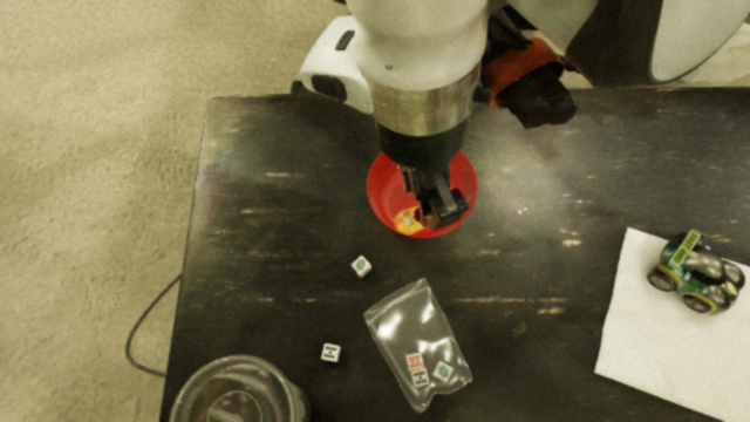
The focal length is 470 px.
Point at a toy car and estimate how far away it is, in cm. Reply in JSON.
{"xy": [670, 273], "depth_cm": 47.8}
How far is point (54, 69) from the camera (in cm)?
112.2
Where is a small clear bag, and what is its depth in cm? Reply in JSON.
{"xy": [401, 331], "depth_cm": 48.9}
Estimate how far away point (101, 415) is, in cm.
85.0
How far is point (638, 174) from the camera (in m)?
0.554
